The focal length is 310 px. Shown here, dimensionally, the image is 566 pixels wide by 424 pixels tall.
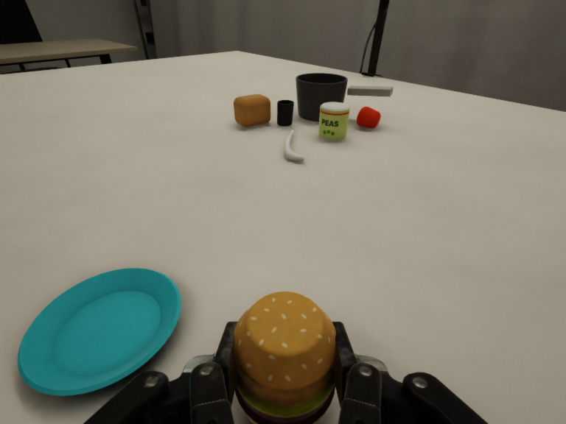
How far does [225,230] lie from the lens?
308 mm

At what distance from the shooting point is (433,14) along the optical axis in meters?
1.35

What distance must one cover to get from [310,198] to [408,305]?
163mm

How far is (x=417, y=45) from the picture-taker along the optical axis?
1442 millimetres

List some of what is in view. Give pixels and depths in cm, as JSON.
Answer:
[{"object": "toy loaf", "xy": [253, 109], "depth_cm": 53.6}, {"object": "toy burger", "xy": [292, 375], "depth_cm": 12.8}, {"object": "green can", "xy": [334, 130], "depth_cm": 49.0}, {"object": "red rounded toy", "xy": [367, 118], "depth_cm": 53.2}, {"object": "blue dish", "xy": [72, 355], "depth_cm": 19.6}, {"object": "black cup", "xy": [287, 112], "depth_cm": 54.4}]

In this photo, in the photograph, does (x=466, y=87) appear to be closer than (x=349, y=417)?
No

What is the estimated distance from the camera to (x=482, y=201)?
1.150 feet

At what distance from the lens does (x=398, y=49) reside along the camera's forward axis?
1.51 m

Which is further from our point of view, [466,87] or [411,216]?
[466,87]

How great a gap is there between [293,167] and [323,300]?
22.8 centimetres

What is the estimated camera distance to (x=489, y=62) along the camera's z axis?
1.27m

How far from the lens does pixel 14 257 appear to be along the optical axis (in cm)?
27.7

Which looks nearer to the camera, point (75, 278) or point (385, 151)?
point (75, 278)

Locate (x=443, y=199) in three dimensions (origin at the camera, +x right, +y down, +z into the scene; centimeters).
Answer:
(18.0, -1.4, 35.4)

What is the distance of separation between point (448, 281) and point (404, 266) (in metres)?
0.04

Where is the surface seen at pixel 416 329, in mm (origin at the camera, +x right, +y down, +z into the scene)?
(91, 80, 214)

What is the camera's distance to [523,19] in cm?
114.5

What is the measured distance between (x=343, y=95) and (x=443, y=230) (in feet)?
1.15
